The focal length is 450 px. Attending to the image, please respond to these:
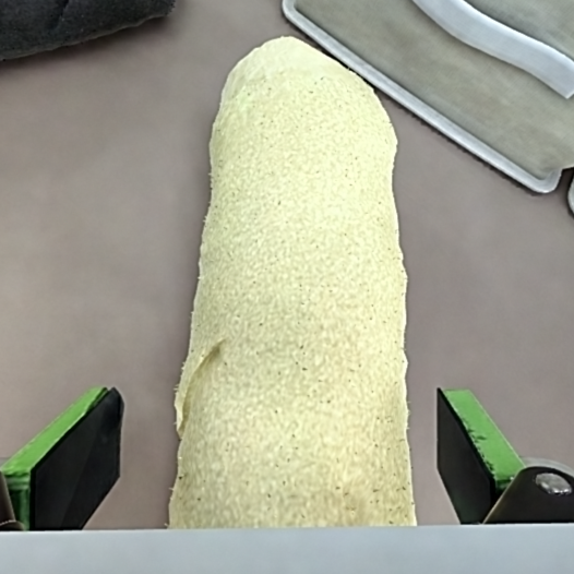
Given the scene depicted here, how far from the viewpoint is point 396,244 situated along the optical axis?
0.163 meters

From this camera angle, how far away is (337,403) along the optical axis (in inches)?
5.33

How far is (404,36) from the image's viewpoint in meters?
0.225

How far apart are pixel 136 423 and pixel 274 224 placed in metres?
0.107

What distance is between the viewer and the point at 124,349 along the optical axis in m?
0.208

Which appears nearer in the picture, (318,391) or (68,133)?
(318,391)

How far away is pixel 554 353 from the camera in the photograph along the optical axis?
0.247 meters

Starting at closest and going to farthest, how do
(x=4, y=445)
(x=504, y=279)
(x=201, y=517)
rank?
(x=201, y=517), (x=4, y=445), (x=504, y=279)

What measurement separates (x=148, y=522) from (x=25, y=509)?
4.35 inches

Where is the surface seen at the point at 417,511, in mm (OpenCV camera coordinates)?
(58, 91, 218)

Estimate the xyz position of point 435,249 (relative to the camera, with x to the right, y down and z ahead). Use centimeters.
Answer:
(8.5, -2.4, 24.7)

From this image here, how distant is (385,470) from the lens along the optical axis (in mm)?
141

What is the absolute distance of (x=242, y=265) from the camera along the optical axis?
0.147m

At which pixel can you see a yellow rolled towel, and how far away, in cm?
(303,361), 13.5 cm

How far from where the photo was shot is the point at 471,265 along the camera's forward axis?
0.249m

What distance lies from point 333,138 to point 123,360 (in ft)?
0.422

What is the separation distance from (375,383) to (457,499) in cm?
3.7
